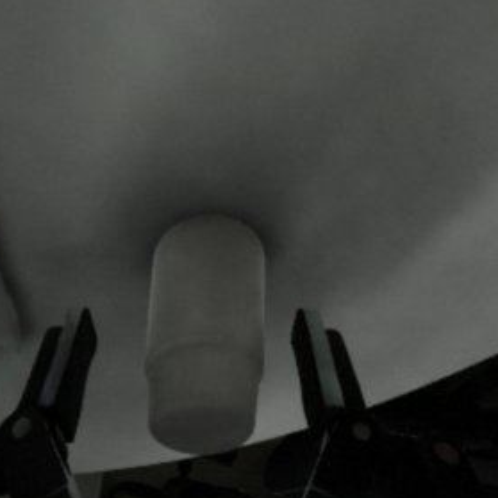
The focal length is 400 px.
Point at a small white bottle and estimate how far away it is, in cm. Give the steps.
Location: (199, 297)
Endpoints: (150, 298), (264, 300)
Apparent span = √((264 − 150)² + (300 − 298)²) = 114 px
Physical span ≈ 3.7 cm
Depth = focal length × physical span ÷ apparent span = 400 × 3.7 ÷ 114 = 13.0 cm
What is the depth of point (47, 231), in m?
0.152
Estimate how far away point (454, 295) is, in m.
0.169
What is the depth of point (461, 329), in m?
0.184
